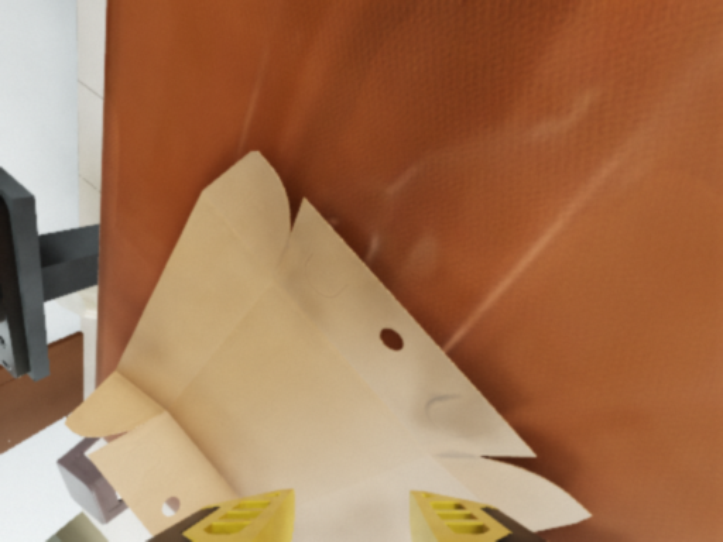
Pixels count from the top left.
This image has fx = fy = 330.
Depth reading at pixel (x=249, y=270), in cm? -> 15.8 cm.
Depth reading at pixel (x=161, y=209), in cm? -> 17.7 cm.
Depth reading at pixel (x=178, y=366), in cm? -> 21.7 cm.
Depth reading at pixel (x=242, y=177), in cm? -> 13.0 cm.
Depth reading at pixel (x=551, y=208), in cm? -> 9.8 cm.
